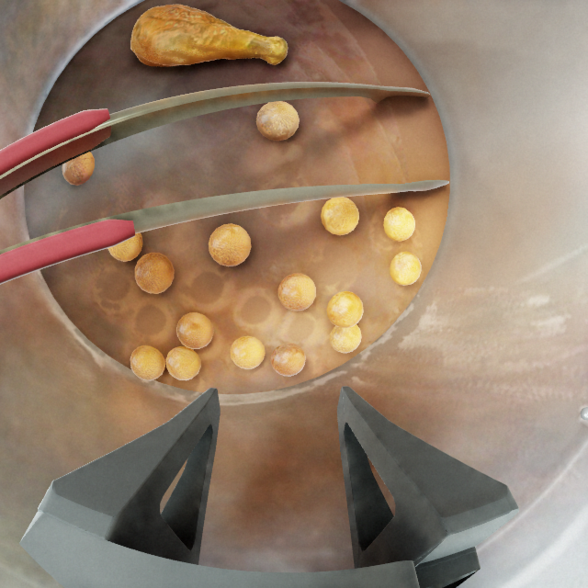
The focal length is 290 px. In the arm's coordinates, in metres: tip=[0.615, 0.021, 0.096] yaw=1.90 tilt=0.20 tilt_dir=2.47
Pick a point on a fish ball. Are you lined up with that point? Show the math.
Fish ball: pixel (223, 247)
Spot straight below the gripper: (258, 316)
Gap right in the picture: about -0.023 m
Gap up in the picture: about 0.049 m
Picture right, in the arm's axes = (cos(yaw), sin(yaw)) = (cos(1.90), sin(1.90)) = (-0.323, 0.946)
Picture up, in the arm's axes = (-sin(yaw), cos(yaw)) = (-0.946, -0.323)
Move = gap right * picture right + gap up * picture up = -0.023 * (-0.323, 0.946) + 0.049 * (-0.946, -0.323) = (-0.039, -0.038) m
Target = tip + move = (0.615, 0.021) + (-0.039, -0.038) = (0.576, -0.017) m
Length of the move = sqrt((-0.039)^2 + (-0.038)^2) = 0.054 m
Lined up (within 0.02 m)? 0.054 >= 0.02, so no
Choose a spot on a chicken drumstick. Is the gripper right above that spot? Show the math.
Chicken drumstick: pixel (202, 33)
Spot straight below the gripper: (258, 316)
Gap right in the picture: about -0.045 m
Gap up in the picture: about 0.187 m
Picture right, in the arm's axes = (cos(yaw), sin(yaw)) = (cos(1.90), sin(1.90)) = (-0.323, 0.946)
Picture up, in the arm's axes = (-sin(yaw), cos(yaw)) = (-0.946, -0.323)
Move = gap right * picture right + gap up * picture up = -0.045 * (-0.323, 0.946) + 0.187 * (-0.946, -0.323) = (-0.162, -0.103) m
Target = tip + move = (0.615, 0.021) + (-0.162, -0.103) = (0.453, -0.082) m
Length of the move = sqrt((-0.162)^2 + (-0.103)^2) = 0.192 m
Lined up (within 0.02 m)? 0.192 >= 0.02, so no
